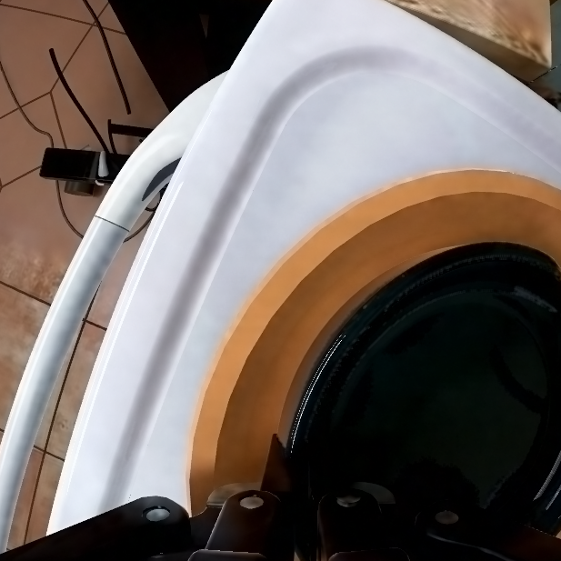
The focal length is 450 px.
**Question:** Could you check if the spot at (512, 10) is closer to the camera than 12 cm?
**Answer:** no

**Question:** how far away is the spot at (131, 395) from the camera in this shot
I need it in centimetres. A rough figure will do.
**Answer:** 15 cm

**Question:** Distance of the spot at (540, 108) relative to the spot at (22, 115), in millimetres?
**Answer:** 1190 mm

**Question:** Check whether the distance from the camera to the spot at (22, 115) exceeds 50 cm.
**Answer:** yes

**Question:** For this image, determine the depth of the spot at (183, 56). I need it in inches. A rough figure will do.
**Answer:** 20 in

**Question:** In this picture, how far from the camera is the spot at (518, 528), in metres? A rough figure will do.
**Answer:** 0.06 m

